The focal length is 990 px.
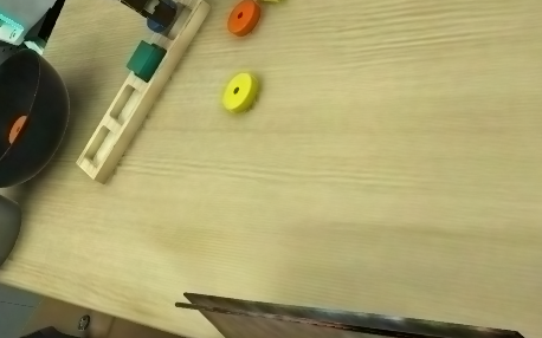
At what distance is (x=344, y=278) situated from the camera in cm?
70.8

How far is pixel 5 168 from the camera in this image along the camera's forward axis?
1067 mm

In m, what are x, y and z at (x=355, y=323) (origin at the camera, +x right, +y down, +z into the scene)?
(0.048, 0.088, 0.574)

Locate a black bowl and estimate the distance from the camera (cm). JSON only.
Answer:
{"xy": [12, 167], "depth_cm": 107.0}

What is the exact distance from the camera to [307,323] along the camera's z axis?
1.955 feet

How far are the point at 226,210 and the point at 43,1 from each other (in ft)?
2.322

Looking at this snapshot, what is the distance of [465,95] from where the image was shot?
0.698 metres

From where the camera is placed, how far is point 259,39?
3.000 ft

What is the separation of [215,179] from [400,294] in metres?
0.258

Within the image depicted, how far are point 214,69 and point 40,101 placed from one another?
9.01 inches

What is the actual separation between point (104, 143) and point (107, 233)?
0.117m

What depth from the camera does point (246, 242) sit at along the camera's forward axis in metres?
0.804

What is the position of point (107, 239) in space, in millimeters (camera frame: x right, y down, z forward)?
(-160, 69, 960)

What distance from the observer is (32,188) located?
1123 millimetres

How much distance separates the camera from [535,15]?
682 mm
